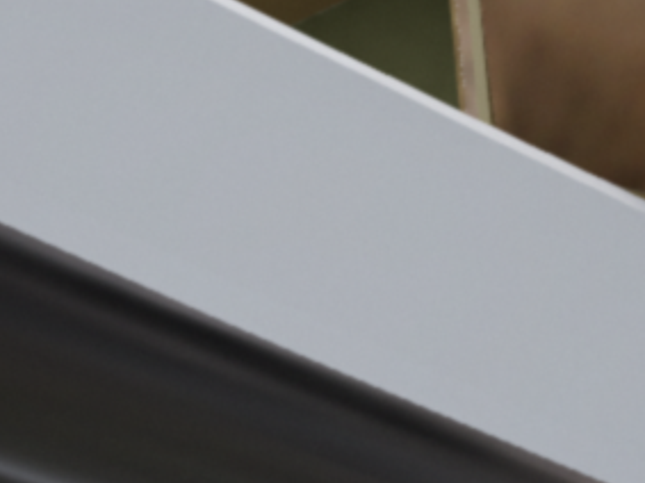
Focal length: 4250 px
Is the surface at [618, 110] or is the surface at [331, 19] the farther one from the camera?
surface at [331, 19]
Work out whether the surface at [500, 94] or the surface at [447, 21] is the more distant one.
surface at [447, 21]
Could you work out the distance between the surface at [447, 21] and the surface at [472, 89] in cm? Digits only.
20.8
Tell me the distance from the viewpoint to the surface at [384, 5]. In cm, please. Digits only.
103.0
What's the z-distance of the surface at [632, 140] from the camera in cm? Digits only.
78.7
